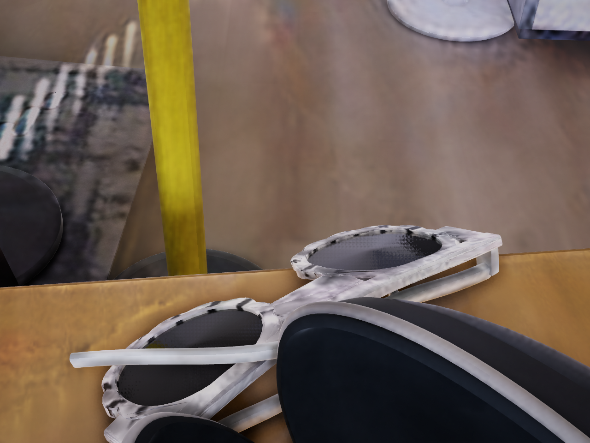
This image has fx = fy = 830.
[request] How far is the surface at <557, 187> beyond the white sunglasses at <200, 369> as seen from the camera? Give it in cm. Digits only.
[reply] 152
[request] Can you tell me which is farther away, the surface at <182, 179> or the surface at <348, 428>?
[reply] surface at <182, 179>
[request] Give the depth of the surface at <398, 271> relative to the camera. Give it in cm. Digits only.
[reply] 21
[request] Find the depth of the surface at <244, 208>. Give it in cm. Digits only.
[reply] 164
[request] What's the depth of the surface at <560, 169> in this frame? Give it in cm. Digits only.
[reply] 175
